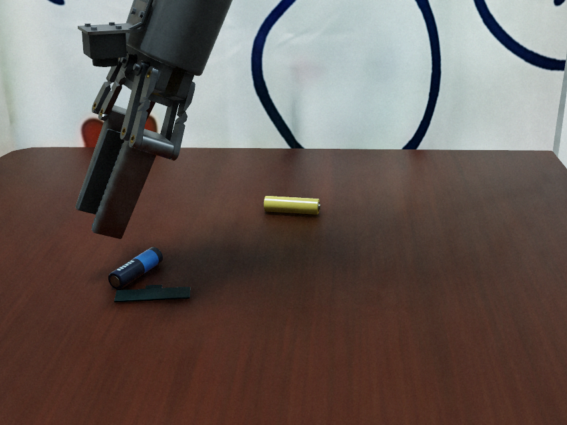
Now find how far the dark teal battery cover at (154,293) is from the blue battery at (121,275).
Roughly 2.8 centimetres.
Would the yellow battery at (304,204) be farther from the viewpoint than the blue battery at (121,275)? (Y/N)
Y.
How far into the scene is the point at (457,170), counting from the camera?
Roughly 78.4 centimetres.
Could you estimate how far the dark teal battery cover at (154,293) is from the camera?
Roughly 55.7 centimetres.
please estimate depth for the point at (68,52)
Roughly 83.7 centimetres.
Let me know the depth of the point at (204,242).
Roughly 64.0 centimetres.
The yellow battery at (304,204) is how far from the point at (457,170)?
Roughly 19.2 centimetres.
